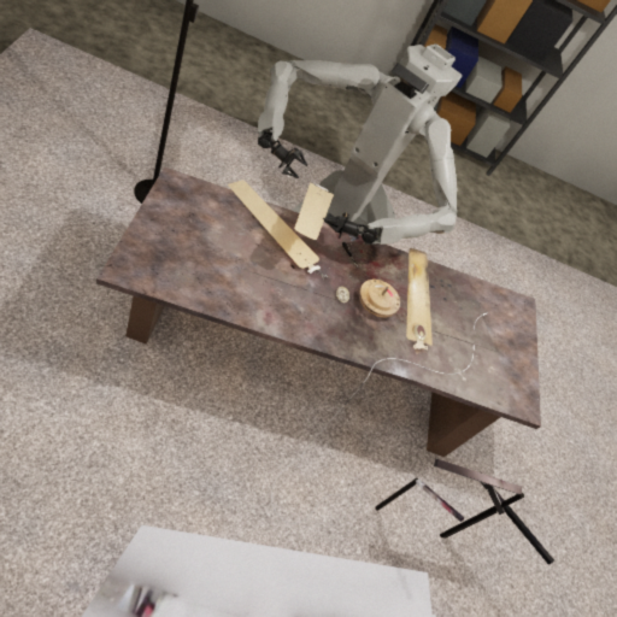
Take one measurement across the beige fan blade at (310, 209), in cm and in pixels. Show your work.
True span ~ 11.2 cm
Edges: (302, 207), (325, 215)
Span in pixels = sqrt((325 - 302)**2 + (215 - 207)**2) = 24 px
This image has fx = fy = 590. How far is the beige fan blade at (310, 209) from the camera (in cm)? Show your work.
Distance from the camera = focal length * true span / span in pixels = 590 * 11.2 / 24 = 275.3 cm
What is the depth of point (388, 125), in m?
2.81
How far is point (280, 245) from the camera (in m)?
2.70
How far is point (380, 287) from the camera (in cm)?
268.8
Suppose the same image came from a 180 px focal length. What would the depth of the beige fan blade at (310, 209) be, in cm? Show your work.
Distance from the camera = focal length * true span / span in pixels = 180 * 11.2 / 24 = 84.0 cm
